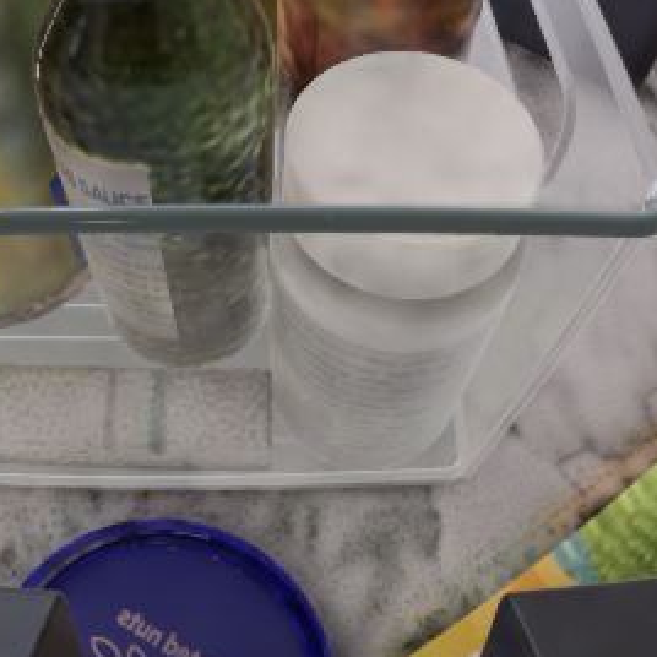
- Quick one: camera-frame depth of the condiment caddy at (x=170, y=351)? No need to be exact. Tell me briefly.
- 13 cm.
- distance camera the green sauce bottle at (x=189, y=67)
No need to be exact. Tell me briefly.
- 12 cm, roughly.
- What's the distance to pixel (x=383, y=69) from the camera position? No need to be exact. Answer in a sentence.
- I'd say 14 cm.
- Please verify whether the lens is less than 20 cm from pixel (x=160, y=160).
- Yes
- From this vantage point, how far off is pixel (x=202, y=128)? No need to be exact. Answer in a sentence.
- The depth is 13 cm.
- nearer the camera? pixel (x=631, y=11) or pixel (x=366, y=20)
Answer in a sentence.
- Pixel (x=366, y=20) is nearer the lens.
